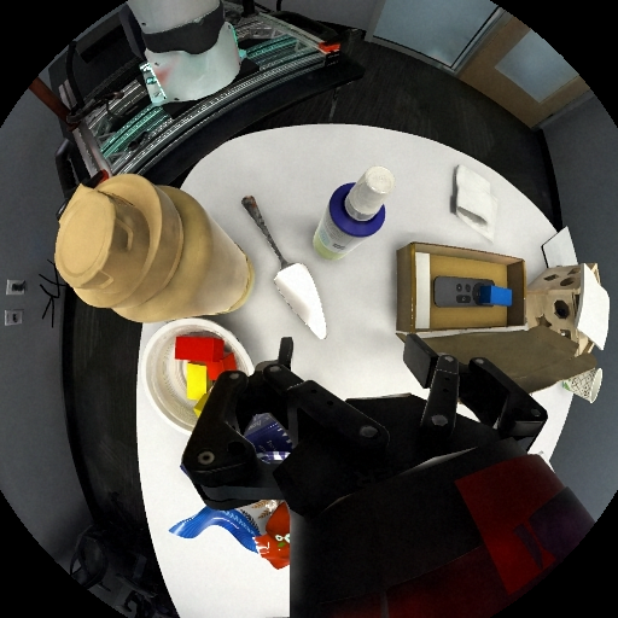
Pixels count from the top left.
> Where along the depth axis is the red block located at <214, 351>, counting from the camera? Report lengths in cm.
Depth: 26.9 centimetres.
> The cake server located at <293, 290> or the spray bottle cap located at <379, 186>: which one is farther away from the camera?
The cake server lies farther out.
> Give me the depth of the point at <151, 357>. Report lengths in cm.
Approximately 26.3 centimetres.
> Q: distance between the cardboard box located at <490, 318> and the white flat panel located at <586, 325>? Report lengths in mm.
Best guess: 194 millimetres.
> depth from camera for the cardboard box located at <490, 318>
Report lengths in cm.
Roughly 35.9 centimetres from the viewpoint.
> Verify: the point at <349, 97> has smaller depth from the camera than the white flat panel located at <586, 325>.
No
